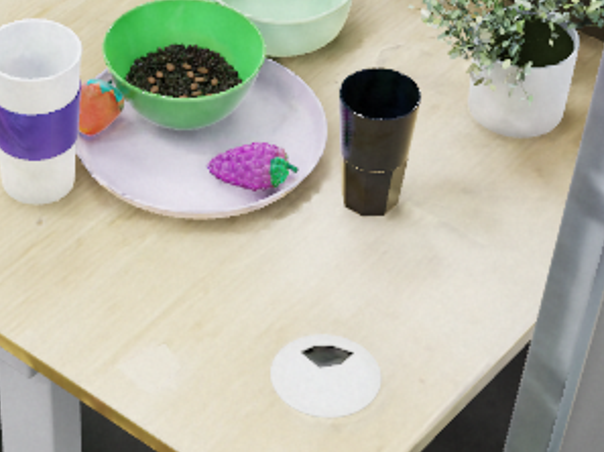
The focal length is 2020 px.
Compute the real length of the black cup seen at x=367, y=135. (in m)
0.14 meters

Depth to the bright green bowl, please. (in m)
2.01 meters

Does the black cup seen at x=367, y=135 measure wider than 0.04 meters across?
yes

Now find how far the purple toy seen at x=263, y=167 is from the black cup seen at x=367, y=135. (in m)
0.12 meters

